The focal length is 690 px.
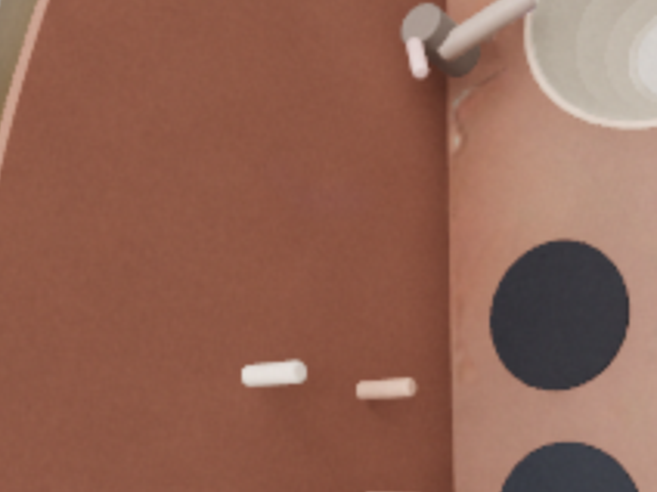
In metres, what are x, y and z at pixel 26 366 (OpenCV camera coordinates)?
(-0.124, 0.048, 0.261)

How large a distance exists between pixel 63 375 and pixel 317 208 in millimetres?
186

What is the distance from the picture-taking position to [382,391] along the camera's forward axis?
1.269 ft

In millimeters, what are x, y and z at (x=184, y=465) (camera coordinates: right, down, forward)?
(-69, 100, 306)

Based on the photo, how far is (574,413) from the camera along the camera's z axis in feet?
1.314

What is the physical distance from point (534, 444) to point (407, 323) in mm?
114

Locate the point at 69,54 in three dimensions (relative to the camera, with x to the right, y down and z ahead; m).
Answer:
(-0.123, -0.086, 0.298)

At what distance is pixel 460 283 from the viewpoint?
19.13 inches

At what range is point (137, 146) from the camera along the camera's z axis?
320mm

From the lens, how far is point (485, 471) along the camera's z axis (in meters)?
0.435

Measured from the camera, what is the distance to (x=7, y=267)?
0.862 feet

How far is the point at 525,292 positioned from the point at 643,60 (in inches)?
9.20

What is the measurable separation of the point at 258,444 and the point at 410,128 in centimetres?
25.9

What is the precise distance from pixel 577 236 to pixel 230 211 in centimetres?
22.5

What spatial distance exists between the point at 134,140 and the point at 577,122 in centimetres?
29.6

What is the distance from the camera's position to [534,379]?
1.384ft

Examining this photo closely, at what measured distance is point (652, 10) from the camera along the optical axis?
0.507 m

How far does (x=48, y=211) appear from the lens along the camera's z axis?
0.281m
